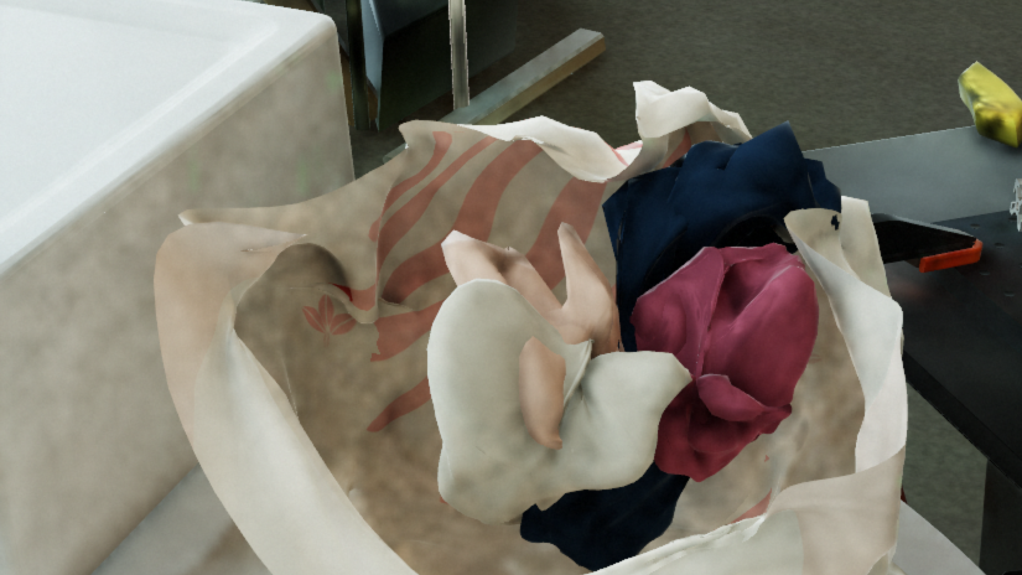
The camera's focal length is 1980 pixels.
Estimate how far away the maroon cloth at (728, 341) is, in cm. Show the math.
Actual span ≈ 8.4 cm
Edges: (712, 246), (747, 444)
Span in the image = √((747 − 712)² + (444 − 246)²) = 201 px
Depth = focal length × actual span / span in the image = 1980 × 8.4 / 201 = 82.7 cm
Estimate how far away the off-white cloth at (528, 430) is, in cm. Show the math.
Actual span ≈ 7.9 cm
Edges: (489, 525), (565, 343)
Span in the image = √((565 − 489)² + (525 − 343)²) = 197 px
Depth = focal length × actual span / span in the image = 1980 × 7.9 / 197 = 79.4 cm
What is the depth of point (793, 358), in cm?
81.8
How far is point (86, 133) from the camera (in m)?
0.942
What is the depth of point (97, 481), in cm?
88.8
